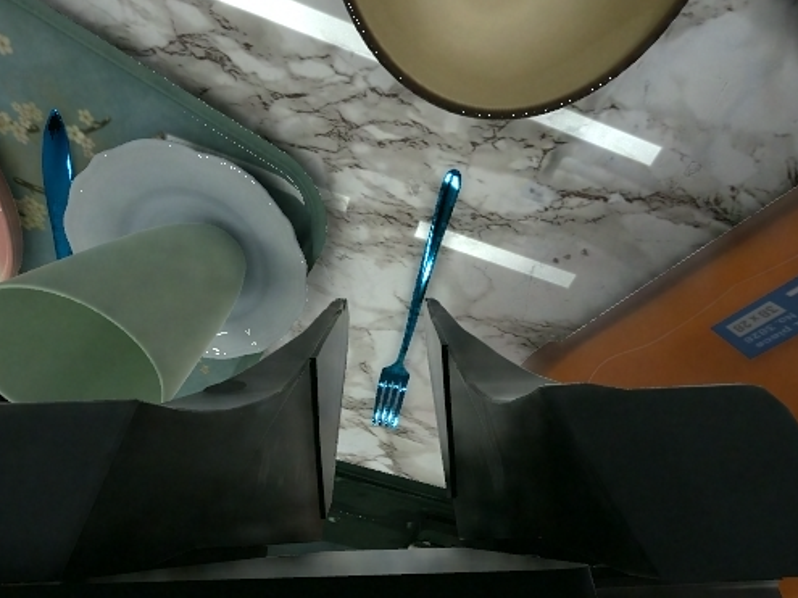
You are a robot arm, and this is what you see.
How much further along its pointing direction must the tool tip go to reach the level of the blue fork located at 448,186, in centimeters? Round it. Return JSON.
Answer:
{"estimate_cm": 9}
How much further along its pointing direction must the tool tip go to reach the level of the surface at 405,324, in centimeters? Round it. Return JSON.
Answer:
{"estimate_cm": 5}
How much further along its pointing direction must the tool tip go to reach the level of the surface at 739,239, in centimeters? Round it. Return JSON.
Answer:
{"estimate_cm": 5}
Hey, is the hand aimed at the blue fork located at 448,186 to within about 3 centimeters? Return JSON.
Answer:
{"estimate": false}
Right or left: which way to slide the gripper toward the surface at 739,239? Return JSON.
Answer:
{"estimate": "right"}
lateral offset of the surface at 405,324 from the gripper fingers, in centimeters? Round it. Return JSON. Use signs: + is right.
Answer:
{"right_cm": 1}
